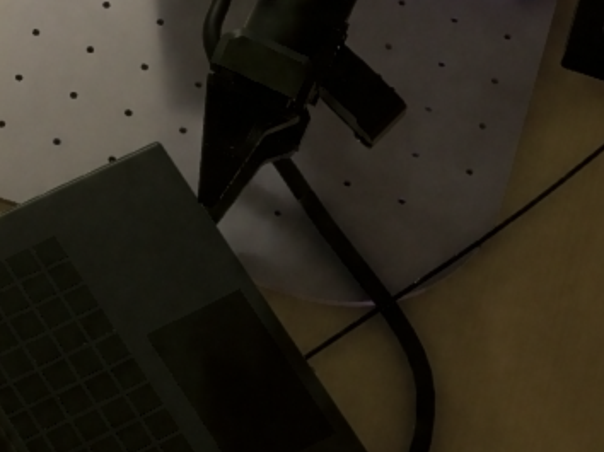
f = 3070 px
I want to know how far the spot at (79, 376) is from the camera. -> 1.8m.
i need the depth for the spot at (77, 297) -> 1.9m.
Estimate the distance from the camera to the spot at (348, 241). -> 2.0m.
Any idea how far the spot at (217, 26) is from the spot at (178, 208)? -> 0.2m.
